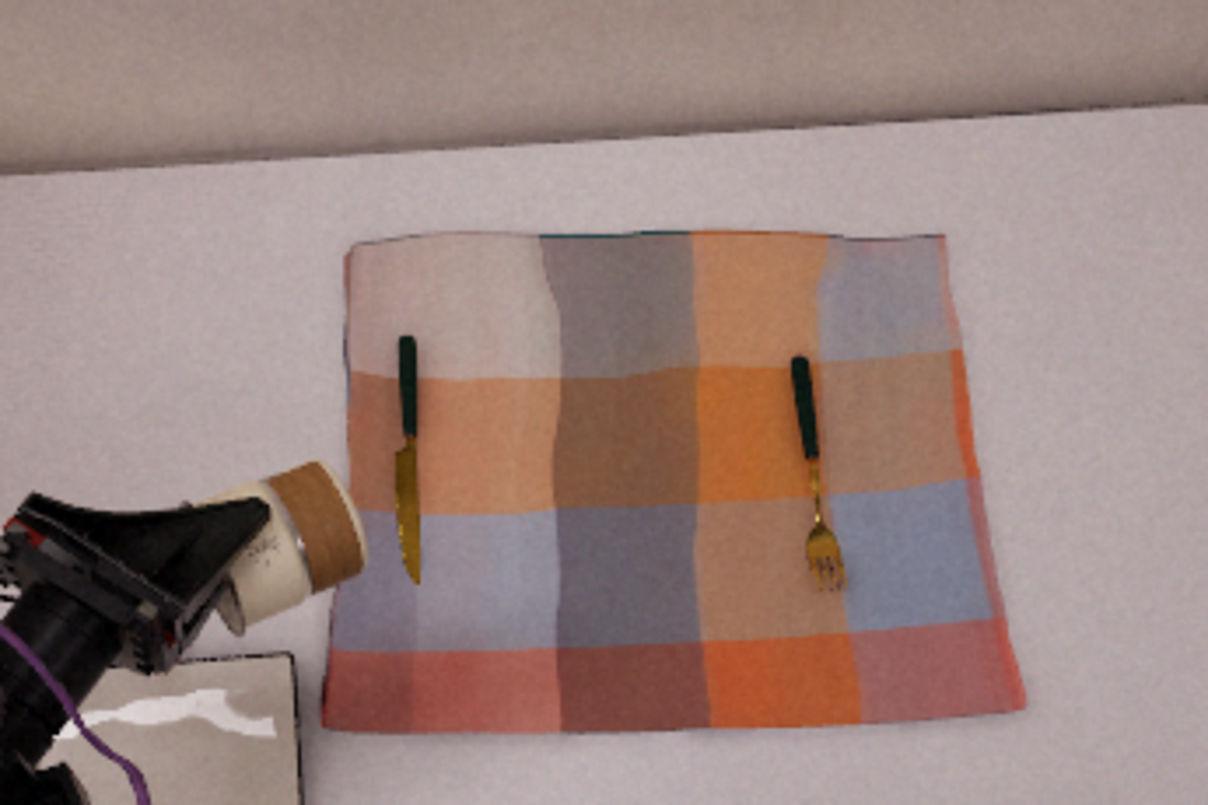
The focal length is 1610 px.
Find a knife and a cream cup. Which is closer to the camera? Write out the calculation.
Knife: at (407, 540), depth ~ 117.8 cm
Cream cup: at (281, 554), depth ~ 84.2 cm
Depths: 84.2 < 117.8
Closer: cream cup
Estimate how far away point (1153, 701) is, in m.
1.131
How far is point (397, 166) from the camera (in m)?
1.287
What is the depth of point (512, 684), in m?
1.144
